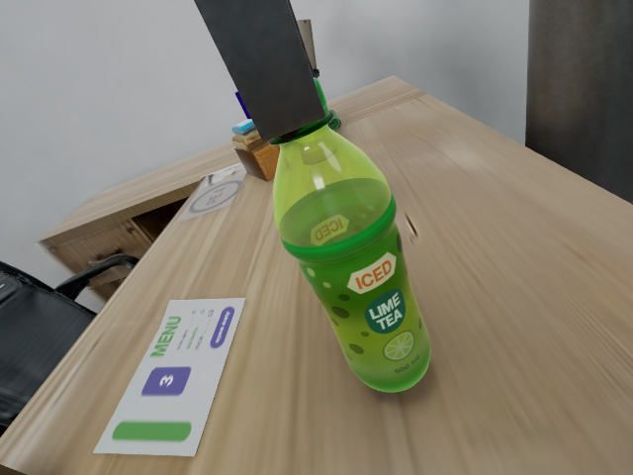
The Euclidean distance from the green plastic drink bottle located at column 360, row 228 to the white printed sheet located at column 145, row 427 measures 318 mm.
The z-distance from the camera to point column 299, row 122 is 115 mm.
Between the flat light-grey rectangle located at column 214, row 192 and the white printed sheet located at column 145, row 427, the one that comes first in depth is the white printed sheet.
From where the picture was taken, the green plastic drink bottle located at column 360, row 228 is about 133 mm away.
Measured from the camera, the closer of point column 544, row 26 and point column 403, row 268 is point column 403, row 268.
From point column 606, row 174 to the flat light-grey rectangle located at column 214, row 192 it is 829 mm.
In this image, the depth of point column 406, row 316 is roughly 178 mm.
